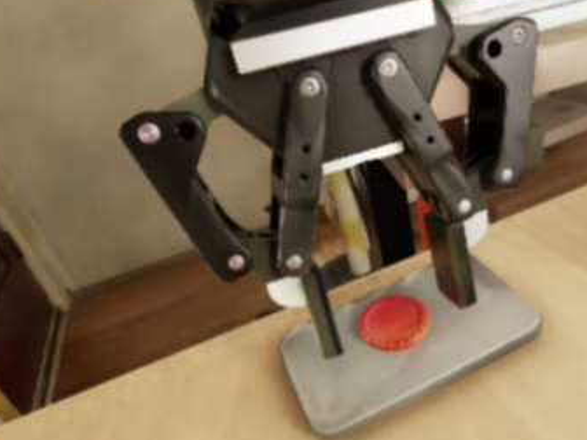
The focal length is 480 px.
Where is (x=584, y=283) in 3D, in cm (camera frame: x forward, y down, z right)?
(21.2, 3.1, 14.1)

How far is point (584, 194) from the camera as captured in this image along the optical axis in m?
0.28

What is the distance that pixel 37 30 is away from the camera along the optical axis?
1549mm

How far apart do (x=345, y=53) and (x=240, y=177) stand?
1738 mm

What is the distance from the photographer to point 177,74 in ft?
5.53

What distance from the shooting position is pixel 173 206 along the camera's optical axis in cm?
15.5

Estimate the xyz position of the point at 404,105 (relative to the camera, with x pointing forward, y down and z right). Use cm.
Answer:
(15.4, -3.6, 3.7)

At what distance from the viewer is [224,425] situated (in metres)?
0.20

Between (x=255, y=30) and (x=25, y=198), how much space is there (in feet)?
5.80

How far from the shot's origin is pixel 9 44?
1545 millimetres

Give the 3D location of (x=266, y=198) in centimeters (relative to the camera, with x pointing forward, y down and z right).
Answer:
(193.9, -7.9, -9.1)

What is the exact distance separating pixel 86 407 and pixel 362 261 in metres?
1.21

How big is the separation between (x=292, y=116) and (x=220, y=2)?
0.04 m

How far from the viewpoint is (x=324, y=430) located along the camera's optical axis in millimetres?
176

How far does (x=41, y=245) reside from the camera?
1775 millimetres

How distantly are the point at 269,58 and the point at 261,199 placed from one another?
1793 millimetres

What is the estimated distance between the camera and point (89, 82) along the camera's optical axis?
163.2 cm
